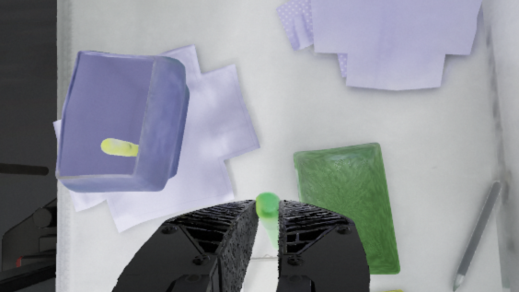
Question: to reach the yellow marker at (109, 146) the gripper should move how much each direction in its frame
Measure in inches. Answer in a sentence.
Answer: The move that takes the tool tip to the yellow marker at (109, 146), in its own frame, is 4.8 inches left, 0.7 inches up and 3.0 inches forward.

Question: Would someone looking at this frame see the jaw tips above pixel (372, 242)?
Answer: Yes.

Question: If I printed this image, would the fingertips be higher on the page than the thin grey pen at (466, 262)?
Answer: Yes.

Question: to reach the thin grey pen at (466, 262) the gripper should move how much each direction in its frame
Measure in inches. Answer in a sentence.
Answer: The move that takes the tool tip to the thin grey pen, in its own frame, is 7.8 inches right, 5.0 inches down and 6.3 inches forward.

